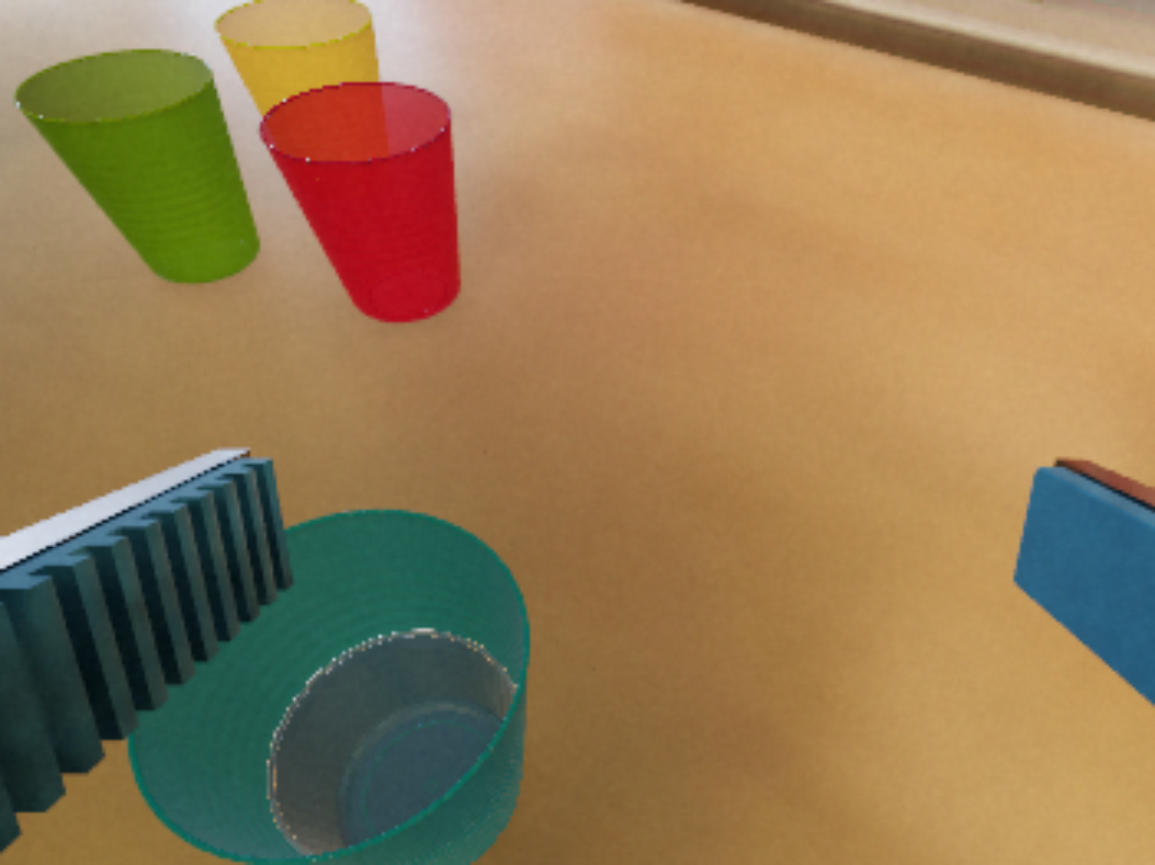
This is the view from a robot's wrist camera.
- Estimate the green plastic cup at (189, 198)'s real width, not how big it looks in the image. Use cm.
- roughly 6.8 centimeters
